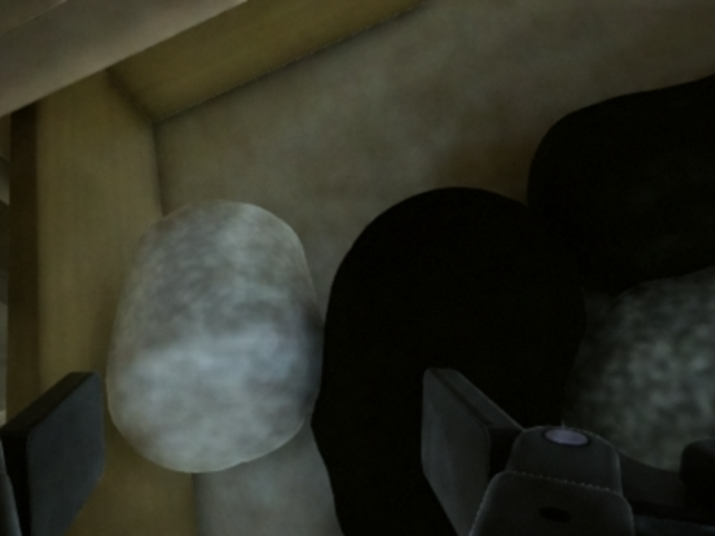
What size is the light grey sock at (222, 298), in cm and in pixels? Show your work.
Actual size: about 9.0 cm
Opposite edges: (202, 472), (234, 202)
Size in pixels = sqrt((234 - 202)^2 + (472 - 202)^2) = 272 px
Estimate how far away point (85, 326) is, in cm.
19.7
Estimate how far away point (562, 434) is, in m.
0.075
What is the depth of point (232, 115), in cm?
29.0
